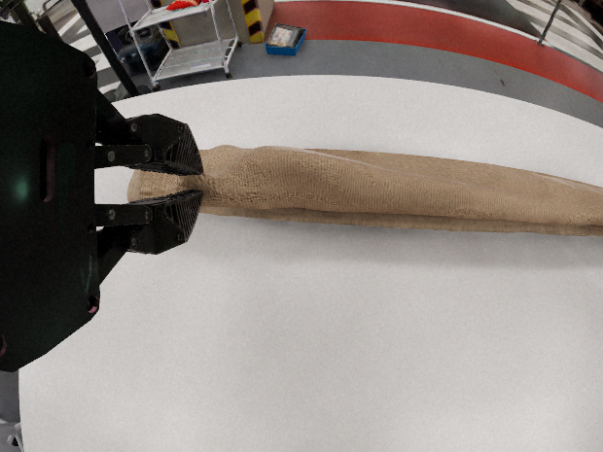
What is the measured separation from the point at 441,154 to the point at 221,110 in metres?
0.255

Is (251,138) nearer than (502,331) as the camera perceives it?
No

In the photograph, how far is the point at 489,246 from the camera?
0.224m

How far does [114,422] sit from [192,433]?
88 mm

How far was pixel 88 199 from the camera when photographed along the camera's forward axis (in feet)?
0.210

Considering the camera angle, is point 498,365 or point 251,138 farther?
point 251,138

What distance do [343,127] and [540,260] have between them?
25.4 cm

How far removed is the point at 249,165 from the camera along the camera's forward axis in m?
0.198

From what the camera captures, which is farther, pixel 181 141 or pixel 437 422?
pixel 437 422

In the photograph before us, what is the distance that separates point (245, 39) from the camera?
165.8cm

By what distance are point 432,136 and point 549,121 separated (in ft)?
0.779

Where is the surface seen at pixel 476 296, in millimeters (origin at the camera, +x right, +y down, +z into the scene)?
(153, 62, 208)

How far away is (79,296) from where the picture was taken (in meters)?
0.060

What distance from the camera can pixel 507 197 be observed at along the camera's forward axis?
0.189 metres

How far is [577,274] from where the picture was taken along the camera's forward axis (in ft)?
0.661

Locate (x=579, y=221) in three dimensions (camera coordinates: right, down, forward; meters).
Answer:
(0.270, -0.005, 0.178)

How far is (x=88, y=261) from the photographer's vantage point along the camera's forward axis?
0.065 m
